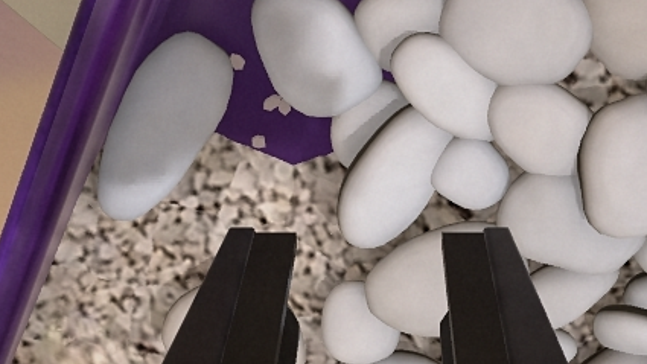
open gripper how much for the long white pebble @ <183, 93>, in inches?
~0.8 in.

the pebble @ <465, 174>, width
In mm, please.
~17 mm.

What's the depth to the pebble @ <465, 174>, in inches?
~9.7 in.

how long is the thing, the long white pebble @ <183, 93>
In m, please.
~0.048 m.

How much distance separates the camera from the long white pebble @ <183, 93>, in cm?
~24.7 cm.

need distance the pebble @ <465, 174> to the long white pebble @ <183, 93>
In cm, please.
~6.7 cm.

